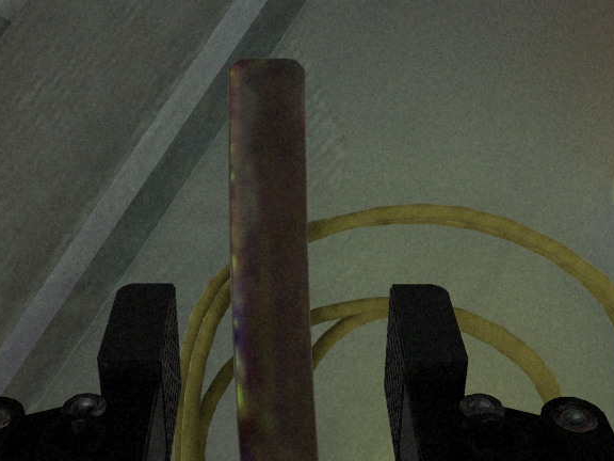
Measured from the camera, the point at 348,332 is 16.3 centimeters away.
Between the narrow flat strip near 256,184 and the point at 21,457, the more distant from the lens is the narrow flat strip near 256,184.
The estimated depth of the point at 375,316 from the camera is 16.3 centimeters.
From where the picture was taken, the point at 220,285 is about 16.2 centimeters away.
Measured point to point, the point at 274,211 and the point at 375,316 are 2.7 centimeters apart.
